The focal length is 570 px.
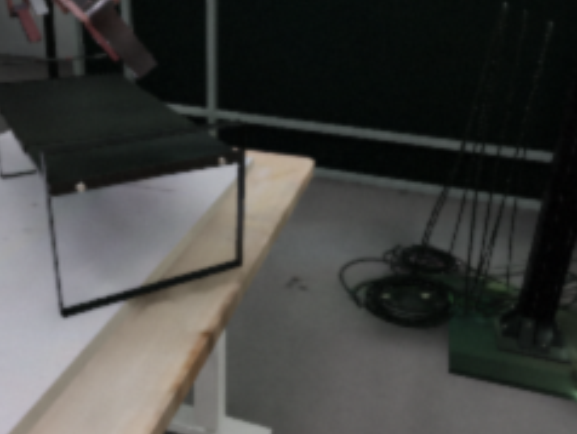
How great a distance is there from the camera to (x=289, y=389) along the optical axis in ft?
4.722

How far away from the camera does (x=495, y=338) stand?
1.639 meters

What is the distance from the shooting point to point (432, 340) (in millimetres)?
1643

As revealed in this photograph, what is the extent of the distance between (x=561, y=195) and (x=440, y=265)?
633 millimetres

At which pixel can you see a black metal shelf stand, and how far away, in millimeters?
(107, 129), 672 millimeters

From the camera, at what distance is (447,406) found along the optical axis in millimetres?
1427

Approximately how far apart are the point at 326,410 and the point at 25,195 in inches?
34.53

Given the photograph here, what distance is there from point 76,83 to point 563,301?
1.615 metres

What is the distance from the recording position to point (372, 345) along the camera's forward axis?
160.7cm

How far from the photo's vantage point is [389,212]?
2.366 meters

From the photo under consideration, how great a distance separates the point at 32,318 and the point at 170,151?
0.734ft

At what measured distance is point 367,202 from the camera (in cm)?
243.9

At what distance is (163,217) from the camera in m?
0.793

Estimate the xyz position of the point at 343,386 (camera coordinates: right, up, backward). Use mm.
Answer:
(131, -413, -1460)

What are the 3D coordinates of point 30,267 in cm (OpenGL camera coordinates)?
(-30.5, -5.8, -65.9)
